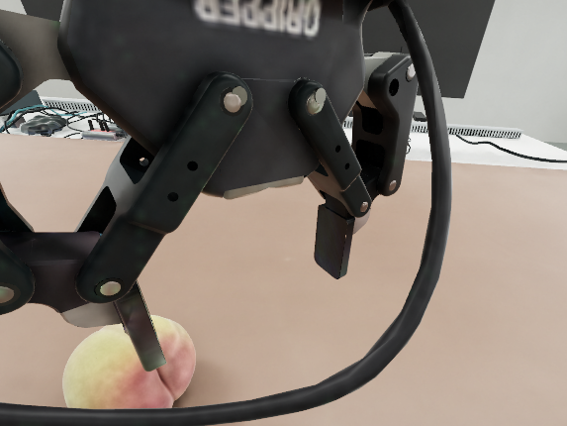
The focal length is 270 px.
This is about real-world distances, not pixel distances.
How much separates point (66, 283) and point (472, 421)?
0.28 m

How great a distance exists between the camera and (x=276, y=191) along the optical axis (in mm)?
581

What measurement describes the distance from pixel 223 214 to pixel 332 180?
40.9 cm

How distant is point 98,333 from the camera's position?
197 millimetres

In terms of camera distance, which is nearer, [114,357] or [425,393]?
[114,357]

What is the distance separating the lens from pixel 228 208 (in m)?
0.52

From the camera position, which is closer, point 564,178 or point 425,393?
point 425,393

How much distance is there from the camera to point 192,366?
0.701 feet

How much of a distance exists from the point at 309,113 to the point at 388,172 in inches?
2.30

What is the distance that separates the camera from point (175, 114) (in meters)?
0.07

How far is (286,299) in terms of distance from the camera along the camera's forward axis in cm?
31.3

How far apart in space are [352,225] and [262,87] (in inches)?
2.91

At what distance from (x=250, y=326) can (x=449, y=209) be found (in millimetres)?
261

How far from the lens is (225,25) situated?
0.229ft

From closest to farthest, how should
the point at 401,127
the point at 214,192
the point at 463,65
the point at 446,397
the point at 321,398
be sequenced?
the point at 321,398 → the point at 214,192 → the point at 401,127 → the point at 446,397 → the point at 463,65

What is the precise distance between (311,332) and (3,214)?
0.25 metres

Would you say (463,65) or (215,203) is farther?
(463,65)

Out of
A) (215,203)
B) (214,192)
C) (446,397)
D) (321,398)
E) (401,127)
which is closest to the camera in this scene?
(321,398)

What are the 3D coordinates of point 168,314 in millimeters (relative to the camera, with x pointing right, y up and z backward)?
(-120, -112, -302)

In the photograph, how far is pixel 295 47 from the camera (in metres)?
0.08

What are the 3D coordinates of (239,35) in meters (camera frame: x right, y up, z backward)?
(-0.009, 0.042, -0.072)

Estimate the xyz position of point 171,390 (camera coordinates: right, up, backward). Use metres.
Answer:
(-0.080, -0.132, -0.199)

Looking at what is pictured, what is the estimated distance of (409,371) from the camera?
8.91 inches
